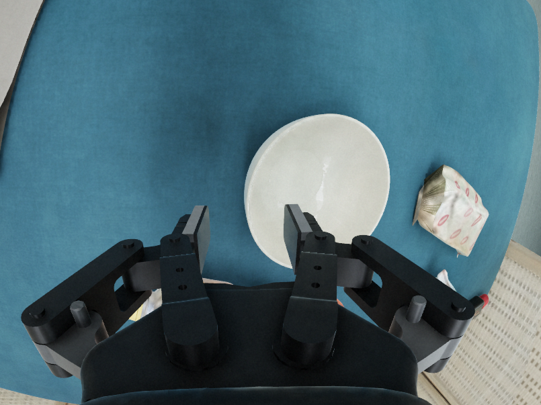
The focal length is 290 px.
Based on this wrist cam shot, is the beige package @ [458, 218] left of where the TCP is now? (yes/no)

No

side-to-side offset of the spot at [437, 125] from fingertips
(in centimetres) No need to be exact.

23 cm to the right

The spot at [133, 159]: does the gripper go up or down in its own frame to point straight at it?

Up

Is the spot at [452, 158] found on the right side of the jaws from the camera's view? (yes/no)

Yes

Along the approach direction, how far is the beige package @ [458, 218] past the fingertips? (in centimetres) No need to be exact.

Approx. 11 cm

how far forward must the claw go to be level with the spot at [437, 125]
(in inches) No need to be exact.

Approx. 6 in

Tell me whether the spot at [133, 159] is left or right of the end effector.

Left

